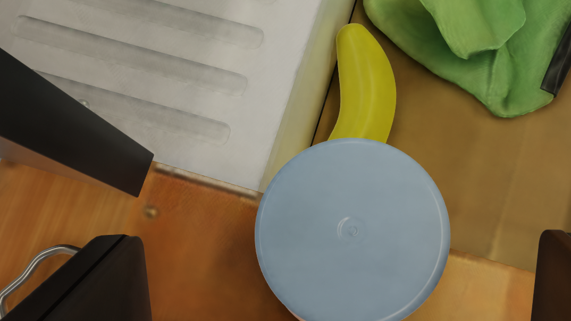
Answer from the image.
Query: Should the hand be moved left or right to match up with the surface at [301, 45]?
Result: Left.
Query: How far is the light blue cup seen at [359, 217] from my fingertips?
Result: Around 17 mm.
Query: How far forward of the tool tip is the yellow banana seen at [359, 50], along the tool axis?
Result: Around 182 mm.
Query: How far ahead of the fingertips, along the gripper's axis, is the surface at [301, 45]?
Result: Around 109 mm.
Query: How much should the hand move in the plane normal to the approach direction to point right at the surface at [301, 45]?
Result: Left 14 mm; up 36 mm.
